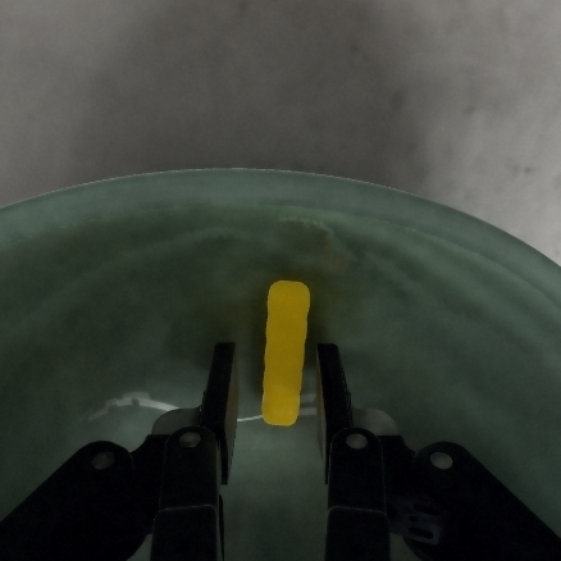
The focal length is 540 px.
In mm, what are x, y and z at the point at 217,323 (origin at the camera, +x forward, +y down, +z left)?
(166, 13, 20)

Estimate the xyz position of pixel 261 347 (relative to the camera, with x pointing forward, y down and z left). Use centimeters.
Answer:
(17.2, 2.2, 0.6)

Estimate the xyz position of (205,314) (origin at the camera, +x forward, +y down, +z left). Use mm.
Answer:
(165, 10, 23)

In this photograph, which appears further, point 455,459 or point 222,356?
point 222,356

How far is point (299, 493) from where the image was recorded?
184 mm

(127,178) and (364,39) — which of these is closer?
(127,178)

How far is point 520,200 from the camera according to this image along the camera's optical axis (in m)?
0.165

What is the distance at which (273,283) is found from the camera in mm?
156

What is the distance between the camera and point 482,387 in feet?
0.462

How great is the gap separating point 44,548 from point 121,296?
2.73 inches

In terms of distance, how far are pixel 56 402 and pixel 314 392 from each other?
8.0 cm

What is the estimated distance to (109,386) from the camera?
16.8 cm

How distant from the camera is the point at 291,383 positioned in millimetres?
162

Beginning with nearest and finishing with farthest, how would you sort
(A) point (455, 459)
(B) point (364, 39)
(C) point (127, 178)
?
(C) point (127, 178)
(A) point (455, 459)
(B) point (364, 39)

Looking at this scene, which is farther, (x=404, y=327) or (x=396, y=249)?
(x=404, y=327)

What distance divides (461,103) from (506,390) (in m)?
0.079

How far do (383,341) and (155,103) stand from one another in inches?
3.69

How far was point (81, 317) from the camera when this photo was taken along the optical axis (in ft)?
0.491

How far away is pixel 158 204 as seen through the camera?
65mm

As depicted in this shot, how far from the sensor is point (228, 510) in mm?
183

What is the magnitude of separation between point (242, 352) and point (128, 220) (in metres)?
0.067

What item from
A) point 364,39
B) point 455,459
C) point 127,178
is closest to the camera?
point 127,178

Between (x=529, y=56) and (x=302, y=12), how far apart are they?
2.47 inches
